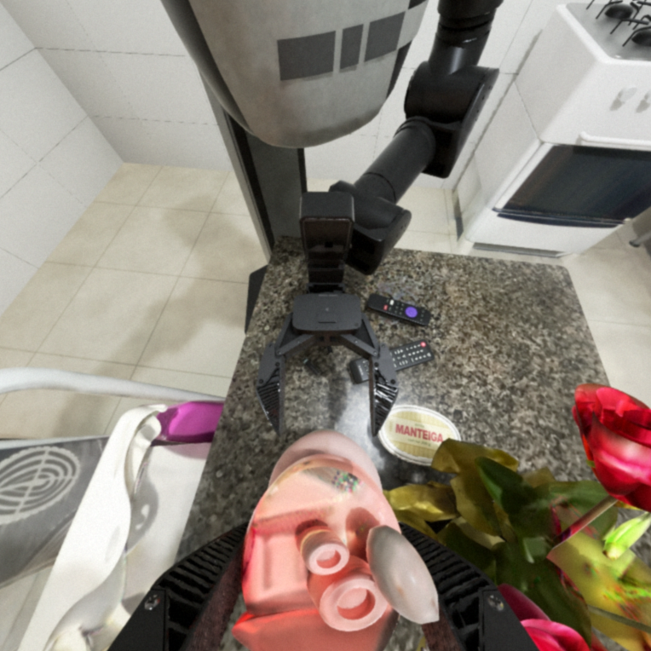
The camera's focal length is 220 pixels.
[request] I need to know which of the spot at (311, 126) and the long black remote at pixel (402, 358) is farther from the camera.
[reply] the long black remote at pixel (402, 358)
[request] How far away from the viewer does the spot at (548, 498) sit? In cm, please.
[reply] 19.3 centimetres
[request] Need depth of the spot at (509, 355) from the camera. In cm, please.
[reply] 45.3 centimetres
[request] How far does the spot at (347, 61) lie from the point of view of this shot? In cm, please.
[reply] 20.8 centimetres
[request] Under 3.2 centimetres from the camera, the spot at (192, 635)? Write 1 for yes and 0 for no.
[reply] 0
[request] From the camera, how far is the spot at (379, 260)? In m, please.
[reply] 0.321 metres
